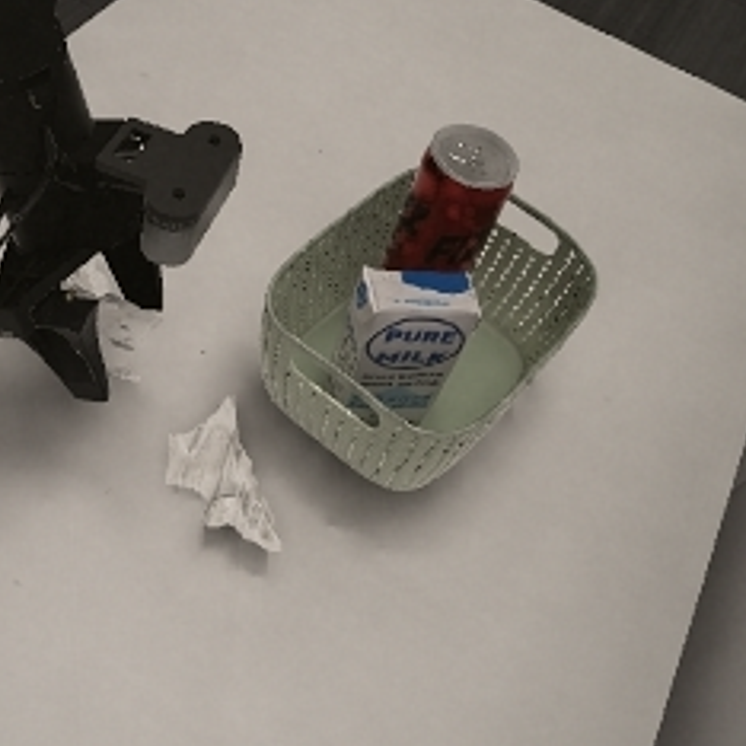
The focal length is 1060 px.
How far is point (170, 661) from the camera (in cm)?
56.1
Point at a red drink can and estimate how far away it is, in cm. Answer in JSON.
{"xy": [454, 189], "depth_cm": 61.6}
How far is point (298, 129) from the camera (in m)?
0.844
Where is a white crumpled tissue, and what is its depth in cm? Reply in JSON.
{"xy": [212, 463], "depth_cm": 62.6}
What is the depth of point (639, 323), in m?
0.788
